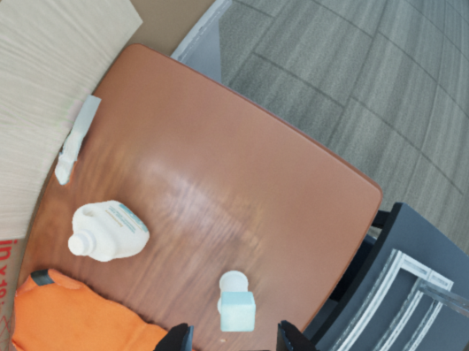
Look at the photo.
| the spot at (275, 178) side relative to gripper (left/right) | Right |
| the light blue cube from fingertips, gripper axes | 0.006 m right, 0.008 m up, 0.022 m forward |
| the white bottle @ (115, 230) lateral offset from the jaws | 0.093 m left |
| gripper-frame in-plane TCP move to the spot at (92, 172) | 0.150 m left, 0.110 m up |
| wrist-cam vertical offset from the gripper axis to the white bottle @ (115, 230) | 0.063 m up |
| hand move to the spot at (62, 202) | 0.194 m left, 0.075 m up, 0.093 m forward |
